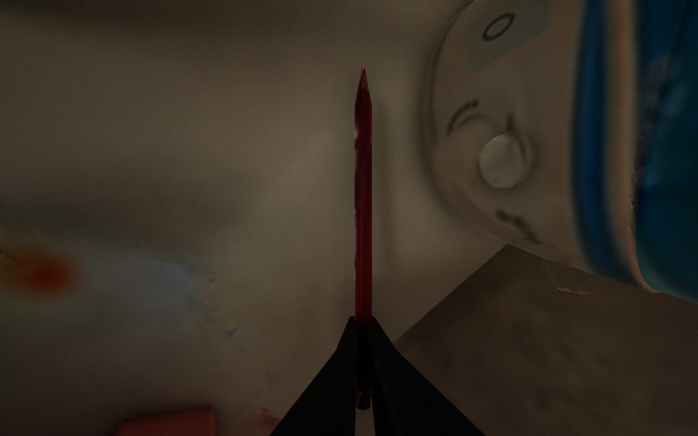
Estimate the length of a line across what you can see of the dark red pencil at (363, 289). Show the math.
Actual span ≈ 16.0 cm
Endpoints: (363, 65), (363, 410)
Apparent span = 410 - 65 = 345 px
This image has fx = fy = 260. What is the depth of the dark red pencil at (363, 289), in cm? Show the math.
Depth = focal length · actual span / apparent span = 260 · 16.0 / 345 = 12.1 cm
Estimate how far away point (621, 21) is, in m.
0.075
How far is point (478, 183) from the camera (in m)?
0.143
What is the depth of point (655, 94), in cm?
7.3
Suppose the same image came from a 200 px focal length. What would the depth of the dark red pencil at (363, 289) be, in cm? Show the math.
Depth = focal length · actual span / apparent span = 200 · 16.0 / 345 = 9.3 cm
